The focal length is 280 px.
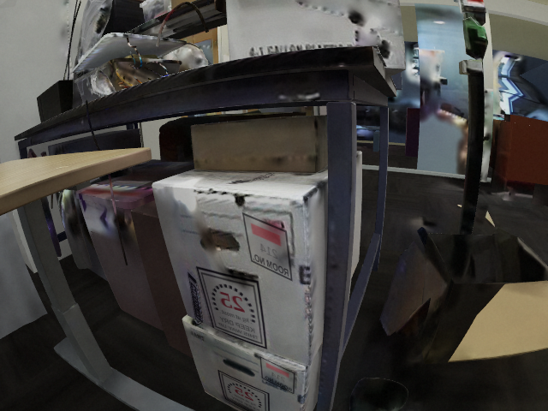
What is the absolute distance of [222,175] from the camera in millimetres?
526

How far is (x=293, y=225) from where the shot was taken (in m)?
0.382

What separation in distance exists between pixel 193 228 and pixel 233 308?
0.573 ft

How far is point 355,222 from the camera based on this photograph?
69.8 centimetres

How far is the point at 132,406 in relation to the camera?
606 mm

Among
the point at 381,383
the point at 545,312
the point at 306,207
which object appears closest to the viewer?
the point at 306,207

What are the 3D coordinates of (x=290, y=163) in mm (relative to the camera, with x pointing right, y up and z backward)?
(29, 73, -490)

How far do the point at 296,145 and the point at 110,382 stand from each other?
0.906 meters

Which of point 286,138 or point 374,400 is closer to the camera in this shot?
point 286,138

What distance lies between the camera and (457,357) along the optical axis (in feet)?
1.333

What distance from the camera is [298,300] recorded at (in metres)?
0.423

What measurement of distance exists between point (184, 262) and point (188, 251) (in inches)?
1.57

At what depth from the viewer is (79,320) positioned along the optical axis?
612 mm

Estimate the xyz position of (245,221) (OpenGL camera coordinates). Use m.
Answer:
(-0.043, -0.024, -0.422)

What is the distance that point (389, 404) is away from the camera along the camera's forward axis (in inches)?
23.02

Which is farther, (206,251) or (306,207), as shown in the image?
(206,251)

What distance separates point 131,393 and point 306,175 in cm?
81.7
